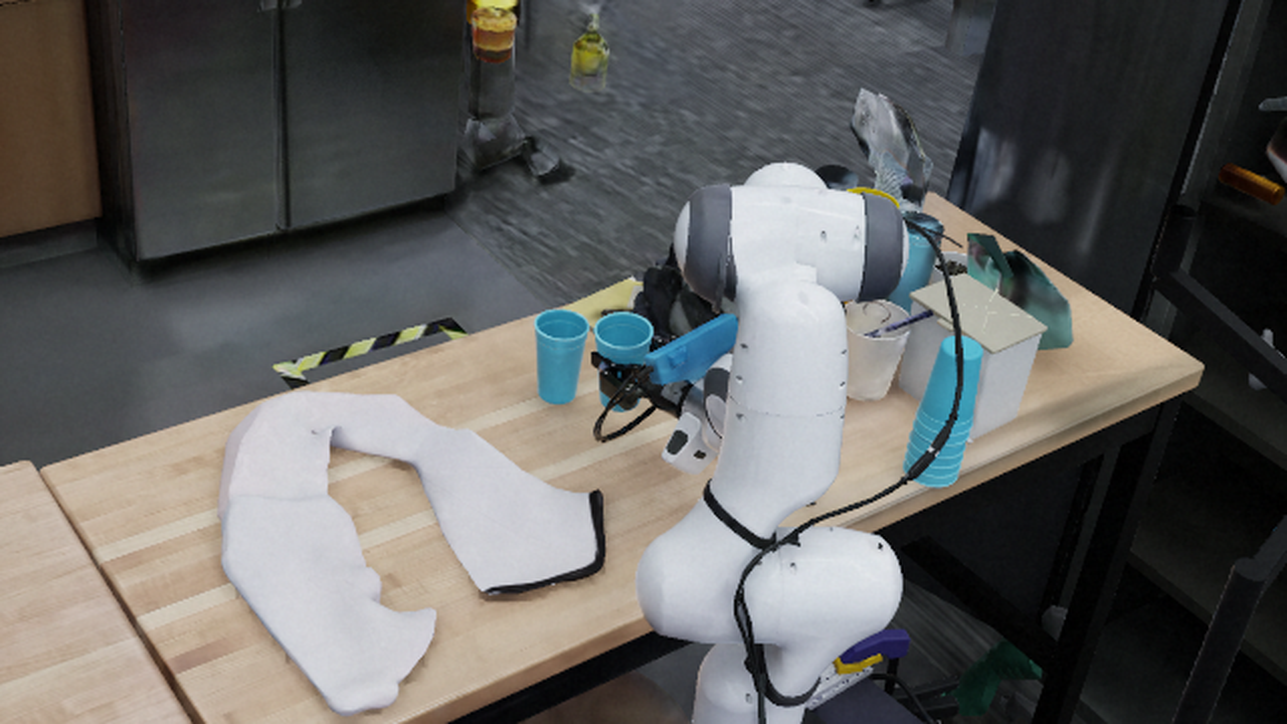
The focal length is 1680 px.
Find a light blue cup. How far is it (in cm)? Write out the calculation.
Location: (624, 330)
Opposite edges: (595, 335), (651, 340)
Apparent size = √((651 − 595)² + (340 − 335)²) = 56 px
Physical size ≈ 7.2 cm
Depth = focal length × physical size / apparent size = 1680 × 7.2 / 56 = 216.0 cm
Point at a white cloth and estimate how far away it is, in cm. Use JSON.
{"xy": [282, 562], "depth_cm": 194.8}
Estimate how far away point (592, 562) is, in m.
2.027
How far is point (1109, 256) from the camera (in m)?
2.959
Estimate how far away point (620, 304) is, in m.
2.510
